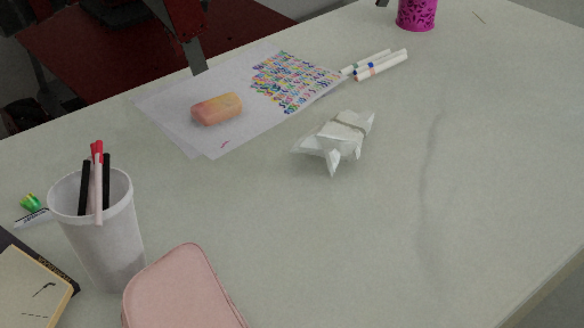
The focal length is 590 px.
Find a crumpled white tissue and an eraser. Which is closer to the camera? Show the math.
Crumpled white tissue: at (342, 142), depth: about 80.2 cm
Eraser: at (233, 106), depth: about 93.8 cm
Compare the depths: 80.2 < 93.8
Answer: crumpled white tissue
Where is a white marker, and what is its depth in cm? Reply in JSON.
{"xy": [372, 73], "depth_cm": 103.9}
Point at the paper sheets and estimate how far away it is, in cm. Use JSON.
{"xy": [286, 89], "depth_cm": 100.9}
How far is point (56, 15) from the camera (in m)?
1.470
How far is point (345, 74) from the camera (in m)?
1.040
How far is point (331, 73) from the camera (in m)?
1.032
